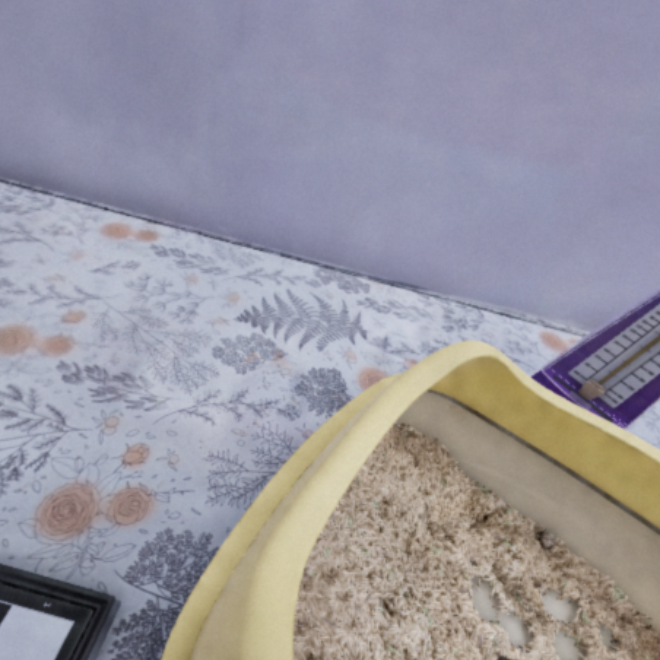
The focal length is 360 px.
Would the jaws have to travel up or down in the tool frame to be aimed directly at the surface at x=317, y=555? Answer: Down.
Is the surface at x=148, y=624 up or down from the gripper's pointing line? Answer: Down.
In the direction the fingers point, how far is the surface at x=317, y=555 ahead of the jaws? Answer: Approximately 13.1 centimeters.
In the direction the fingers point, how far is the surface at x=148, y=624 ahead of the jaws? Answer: Approximately 12.1 centimeters.
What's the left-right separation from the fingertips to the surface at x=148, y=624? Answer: Left 10.1 centimeters.
